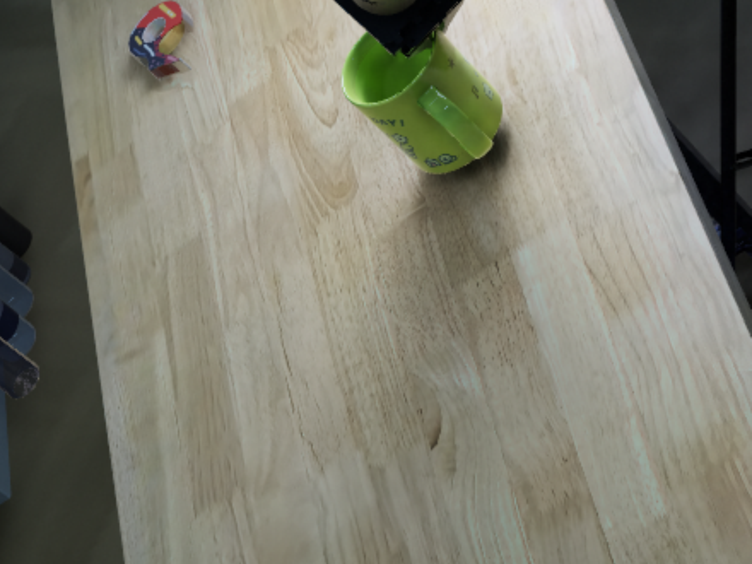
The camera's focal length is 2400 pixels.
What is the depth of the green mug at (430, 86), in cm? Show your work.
Physical size ≈ 8.2 cm
Edges: (384, 133), (463, 54)
Size in the image = √((463 − 384)² + (133 − 54)²) = 112 px
Distance from the camera = focal length × physical size / size in the image = 2400 × 8.2 / 112 = 175.7 cm
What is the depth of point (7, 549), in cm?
310.9
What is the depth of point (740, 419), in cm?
151.0
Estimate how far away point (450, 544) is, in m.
1.609
